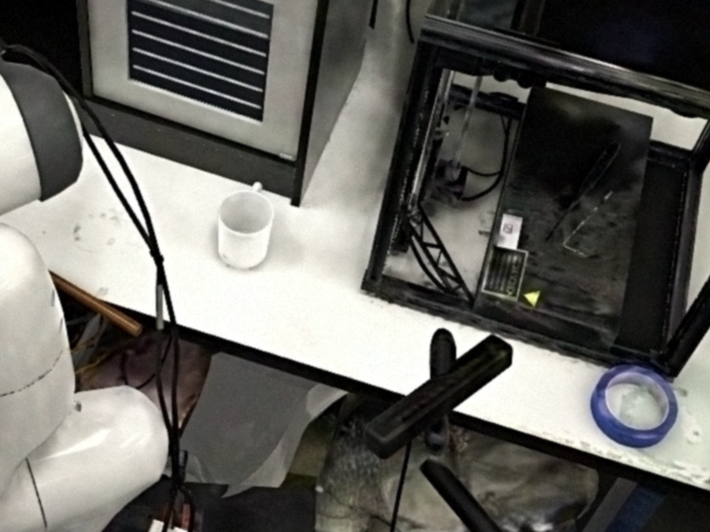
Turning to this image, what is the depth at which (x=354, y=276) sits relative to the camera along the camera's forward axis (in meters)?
1.624

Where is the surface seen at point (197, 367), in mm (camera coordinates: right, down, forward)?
(-231, 149, 1812)

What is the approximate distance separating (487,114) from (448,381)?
738 millimetres

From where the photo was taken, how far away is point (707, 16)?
1357mm

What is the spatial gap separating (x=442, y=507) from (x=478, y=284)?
13.42 inches

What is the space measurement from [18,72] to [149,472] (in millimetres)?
388

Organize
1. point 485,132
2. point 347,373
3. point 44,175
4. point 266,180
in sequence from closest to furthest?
point 44,175
point 347,373
point 266,180
point 485,132

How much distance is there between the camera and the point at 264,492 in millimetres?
1554

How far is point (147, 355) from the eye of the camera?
1811 millimetres

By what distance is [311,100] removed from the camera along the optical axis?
150.6 cm

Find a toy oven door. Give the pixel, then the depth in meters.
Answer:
(149,7), 1.489 meters

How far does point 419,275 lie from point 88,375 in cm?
52.0

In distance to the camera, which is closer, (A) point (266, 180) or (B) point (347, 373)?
(B) point (347, 373)

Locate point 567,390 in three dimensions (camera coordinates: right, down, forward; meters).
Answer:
(0.266, 0.156, 1.564)

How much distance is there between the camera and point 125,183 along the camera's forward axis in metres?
1.665

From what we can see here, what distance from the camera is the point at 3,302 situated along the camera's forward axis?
876 mm

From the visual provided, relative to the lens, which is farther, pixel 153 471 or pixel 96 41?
pixel 96 41

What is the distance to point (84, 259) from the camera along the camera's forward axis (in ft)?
5.202

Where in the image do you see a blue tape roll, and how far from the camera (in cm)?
(619,432), 151.1 cm
